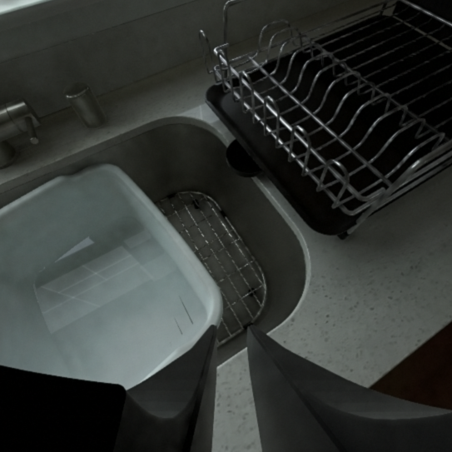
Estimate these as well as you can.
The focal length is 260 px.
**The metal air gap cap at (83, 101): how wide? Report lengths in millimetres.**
41 mm

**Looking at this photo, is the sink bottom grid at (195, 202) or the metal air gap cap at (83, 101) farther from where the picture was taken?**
the sink bottom grid

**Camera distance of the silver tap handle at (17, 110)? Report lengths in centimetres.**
39.8 cm

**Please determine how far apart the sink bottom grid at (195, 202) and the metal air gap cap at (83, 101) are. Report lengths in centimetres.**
31.7 cm

